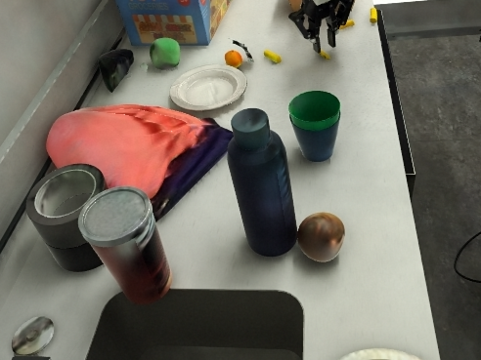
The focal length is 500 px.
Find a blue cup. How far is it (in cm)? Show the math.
Position in the image: (311, 141)
Edge pixels: (296, 138), (337, 135)
Span in the image = √((337 - 296)² + (138 - 135)²) = 41 px
True span ≈ 6.3 cm
Depth = focal length · true span / span in the image = 500 · 6.3 / 41 = 76.8 cm
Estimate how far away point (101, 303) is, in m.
0.666
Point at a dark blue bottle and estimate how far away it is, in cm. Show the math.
Position in the image: (252, 180)
Edge pixels: (237, 200), (291, 189)
Span in the image = √((291 - 237)² + (200 - 189)²) = 55 px
True span ≈ 6.9 cm
Depth = focal length · true span / span in the image = 500 · 6.9 / 55 = 62.7 cm
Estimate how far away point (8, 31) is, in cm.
82.8
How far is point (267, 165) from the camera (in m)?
0.572
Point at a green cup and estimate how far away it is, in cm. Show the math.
Position in the image: (323, 112)
Edge pixels: (289, 110), (338, 110)
Span in the image = 338 - 289 = 49 px
True span ≈ 7.7 cm
Depth = focal length · true span / span in the image = 500 · 7.7 / 49 = 78.6 cm
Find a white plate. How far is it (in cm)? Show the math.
Position in the image: (202, 97)
Edge pixels: (170, 97), (247, 78)
Span in the image = √((247 - 170)² + (97 - 78)²) = 79 px
True span ≈ 15.7 cm
Depth = focal length · true span / span in the image = 500 · 15.7 / 79 = 99.4 cm
